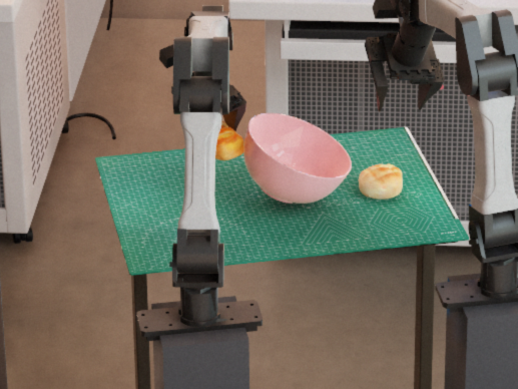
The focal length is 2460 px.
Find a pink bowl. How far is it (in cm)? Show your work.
Pixel: (291, 172)
Opposite edges: (245, 137), (339, 184)
Size in the image = √((339 - 245)² + (184 - 137)²) = 105 px
True size ≈ 18.6 cm
Distance from the camera = focal length · true size / size in the image = 2460 · 18.6 / 105 = 435.8 cm
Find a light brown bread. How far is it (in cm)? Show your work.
Pixel: (371, 184)
Opposite edges: (358, 181), (402, 181)
Size in the image = 402 - 358 = 44 px
True size ≈ 7.9 cm
Distance from the camera = focal length · true size / size in the image = 2460 · 7.9 / 44 = 441.7 cm
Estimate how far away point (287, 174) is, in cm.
430.8
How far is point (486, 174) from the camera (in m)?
3.971
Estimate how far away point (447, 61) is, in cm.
513.5
